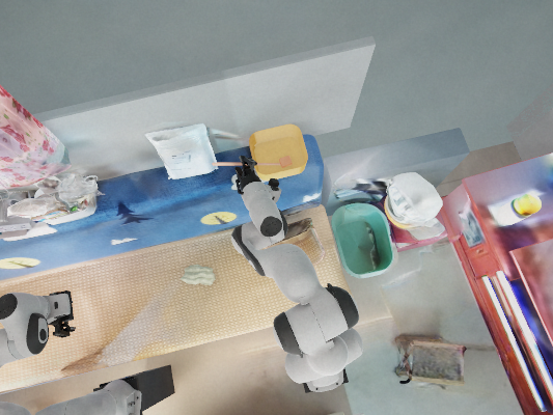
the stool located at <434, 369> depth value: 1.91 meters.
depth gap the green plastic basket located at <367, 238> vs the yellow container located at <269, 141>: 0.68 meters.
the spot at <418, 356> depth: 1.93 meters.
